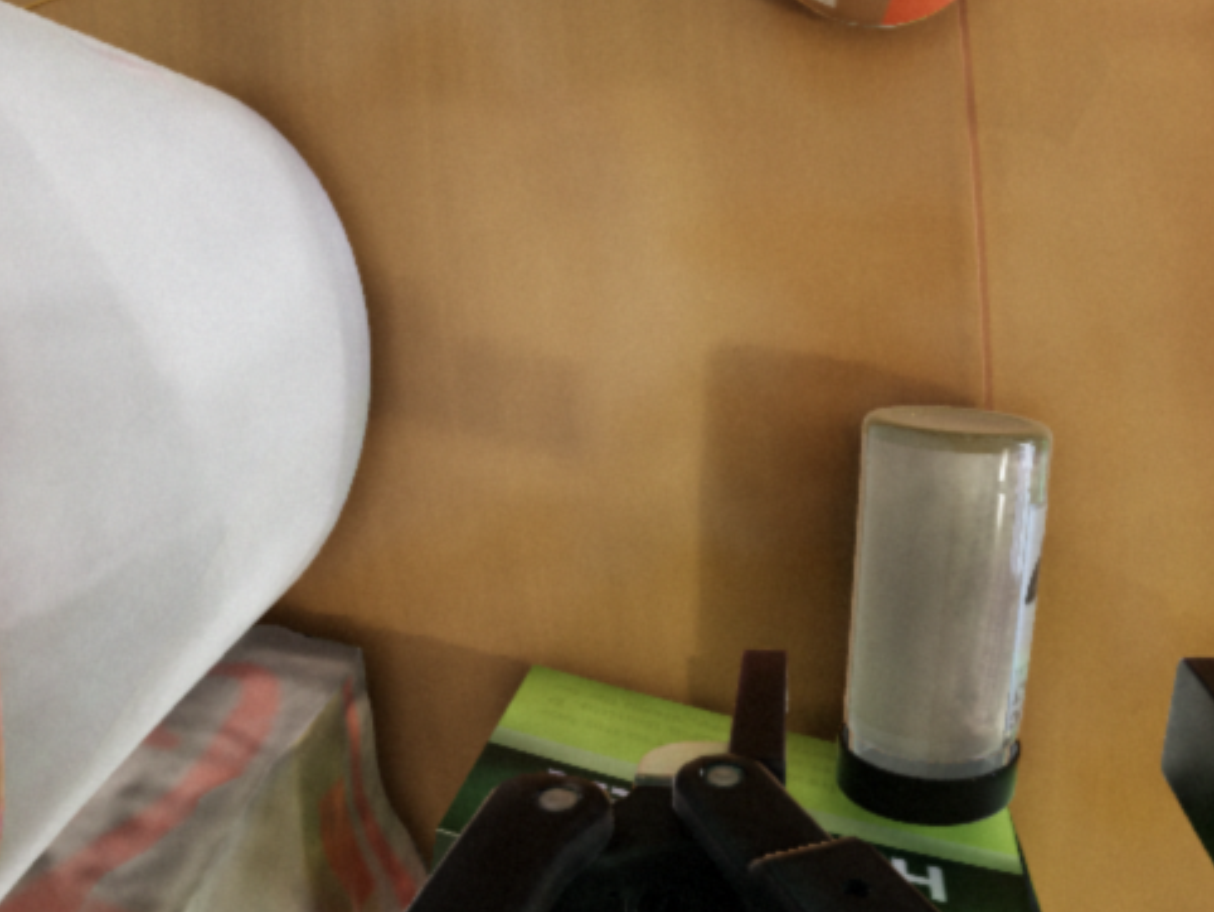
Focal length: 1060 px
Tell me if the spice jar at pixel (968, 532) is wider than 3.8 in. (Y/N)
N
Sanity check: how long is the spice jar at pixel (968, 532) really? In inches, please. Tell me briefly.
Probably 3.3 in.
